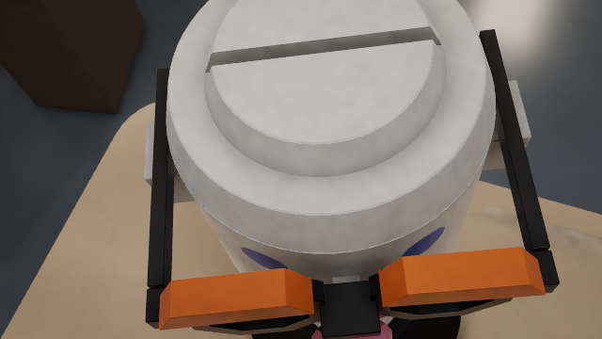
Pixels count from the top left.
1. Is it the case that pixel x=75, y=62 lies farther from the camera than the glasses at x=474, y=272? (yes/no)
yes
2. the camera and pixel x=527, y=4 more than 100 in apart? (yes/no)
no
3. Along the viewing direction, how far away is pixel x=39, y=250?
about 53.3 in
4. What's nearer the camera in this picture, pixel x=139, y=291 or pixel x=293, y=243?
pixel x=293, y=243
5. Depth reading at pixel x=165, y=130?
about 6.7 in
